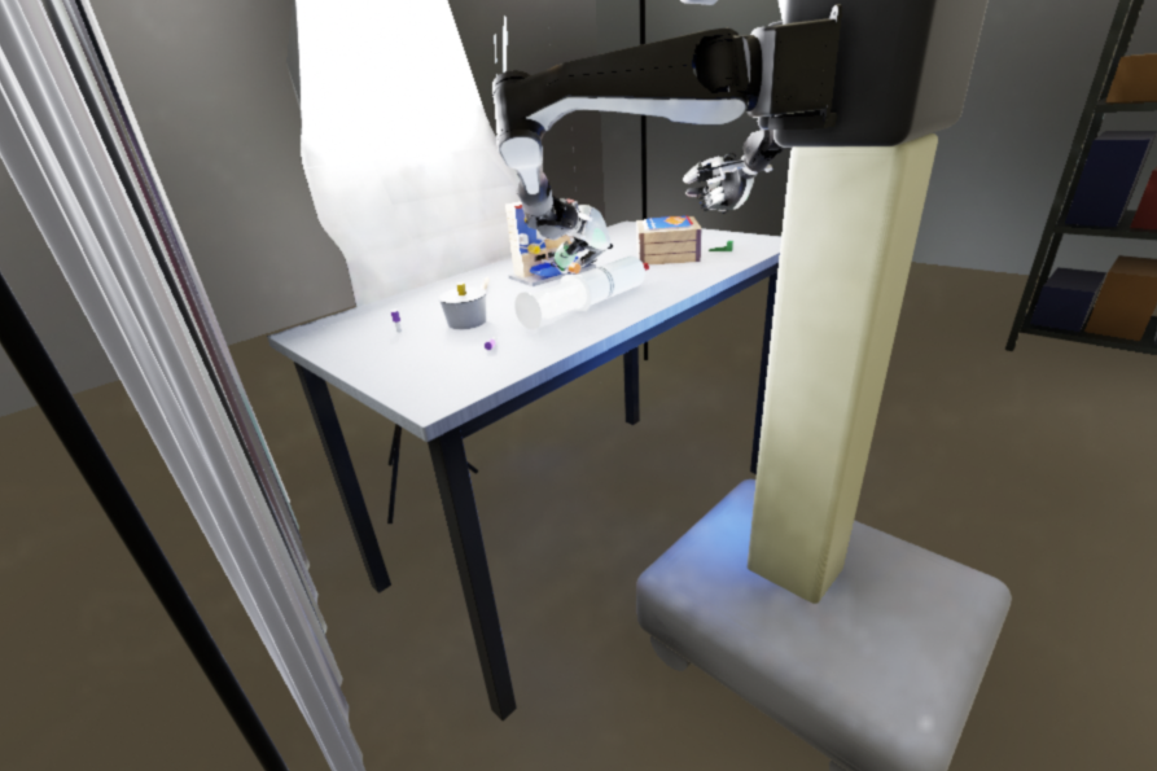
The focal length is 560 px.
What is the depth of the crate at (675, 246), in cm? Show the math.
Physical size ≈ 15.6 cm
Edge pixels: (636, 243), (700, 239)
Size in the image = √((700 − 636)² + (243 − 239)²) = 64 px
Distance from the camera = focal length × physical size / size in the image = 560 × 15.6 / 64 = 136.5 cm
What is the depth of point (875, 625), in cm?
105.3
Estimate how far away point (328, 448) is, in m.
1.293
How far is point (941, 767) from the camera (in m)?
0.852
